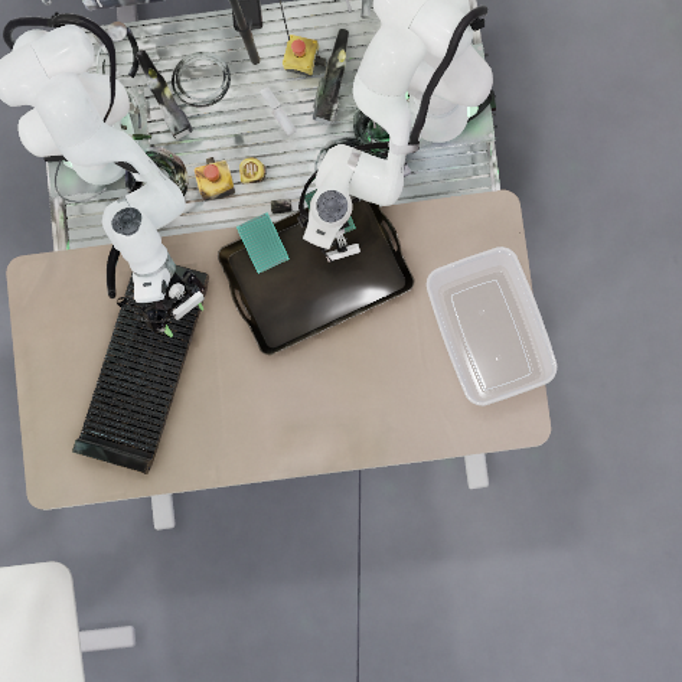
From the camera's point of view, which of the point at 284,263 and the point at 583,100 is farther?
the point at 583,100

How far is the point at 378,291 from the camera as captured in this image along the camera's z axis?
4527 mm

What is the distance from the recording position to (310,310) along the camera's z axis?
453.1cm

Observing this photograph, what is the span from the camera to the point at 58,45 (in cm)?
405.1

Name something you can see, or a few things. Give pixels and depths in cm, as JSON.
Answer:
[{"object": "white translucent box", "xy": [488, 366], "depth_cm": 447.3}, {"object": "green circuit board", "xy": [261, 250], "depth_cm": 455.1}, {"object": "black pcb rack", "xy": [101, 446], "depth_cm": 447.0}, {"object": "emergency stop button", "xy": [219, 182], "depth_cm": 468.3}]

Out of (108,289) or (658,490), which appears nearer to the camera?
(108,289)

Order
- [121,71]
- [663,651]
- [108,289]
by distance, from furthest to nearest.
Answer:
1. [663,651]
2. [121,71]
3. [108,289]

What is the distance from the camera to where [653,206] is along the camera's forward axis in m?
5.426

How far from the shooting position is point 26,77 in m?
4.048

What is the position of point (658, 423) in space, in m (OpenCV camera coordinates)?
(0.858, 0.222, 5.314)

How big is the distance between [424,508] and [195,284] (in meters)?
1.222

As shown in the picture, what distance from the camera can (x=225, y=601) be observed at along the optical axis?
17.442 ft

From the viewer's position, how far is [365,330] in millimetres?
4516

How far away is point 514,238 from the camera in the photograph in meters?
4.529

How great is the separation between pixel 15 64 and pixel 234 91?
0.837 meters

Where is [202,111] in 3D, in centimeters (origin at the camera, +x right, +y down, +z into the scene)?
(-33.5, -55.5, 477.5)

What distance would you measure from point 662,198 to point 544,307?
44.7 cm

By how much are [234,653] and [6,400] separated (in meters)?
0.953
